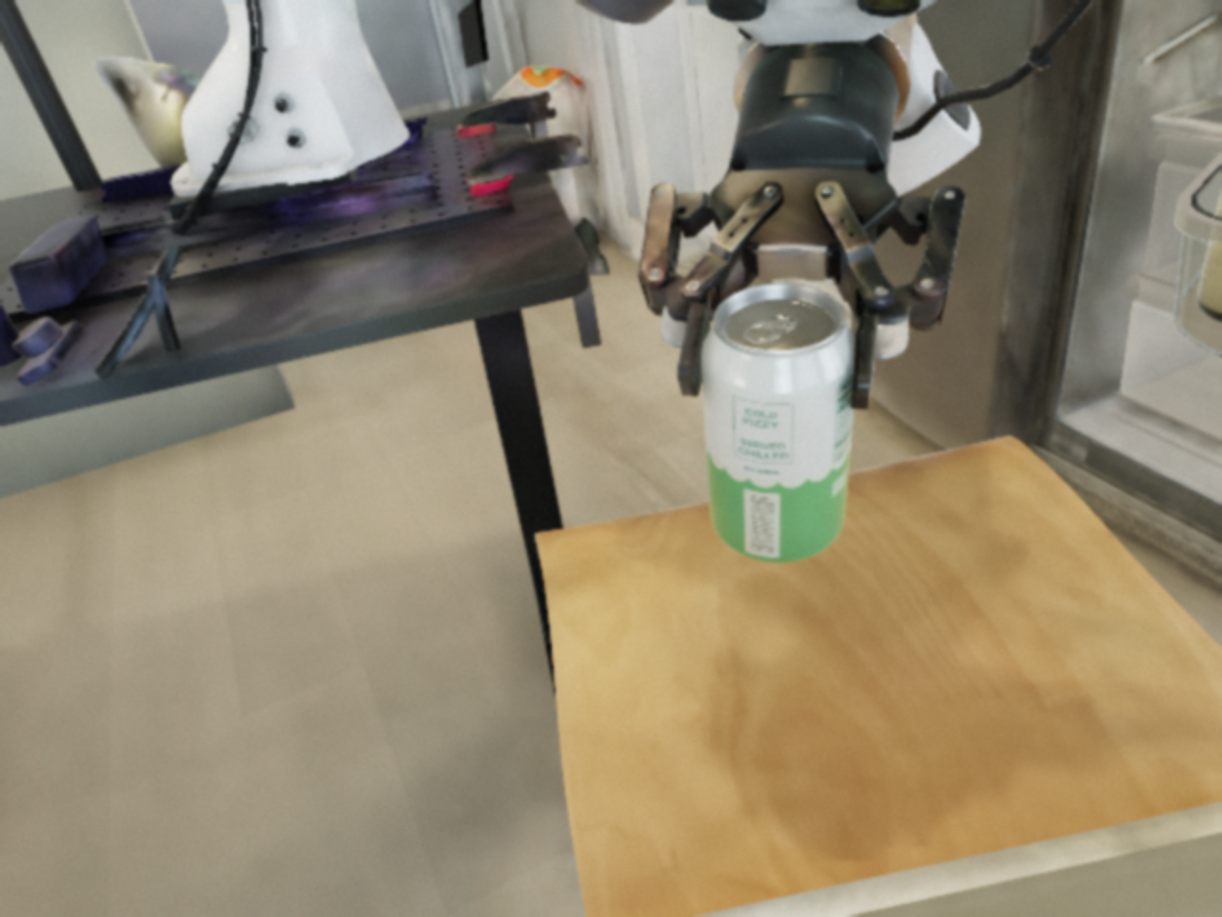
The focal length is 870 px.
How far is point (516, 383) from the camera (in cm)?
100.3
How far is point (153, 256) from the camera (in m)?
0.775
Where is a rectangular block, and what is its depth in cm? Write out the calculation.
Pixel: (83, 247)
Endpoints: (38, 239), (82, 288)
Size in the image = √((82 − 38)² + (288 − 239)²) = 66 px
Actual size ≈ 5.2 cm
Distance = focal length × actual size ÷ size in the image = 870 × 5.2 ÷ 66 = 68.5 cm
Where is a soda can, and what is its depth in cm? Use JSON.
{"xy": [787, 398], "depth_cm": 34.7}
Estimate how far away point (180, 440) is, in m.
2.026
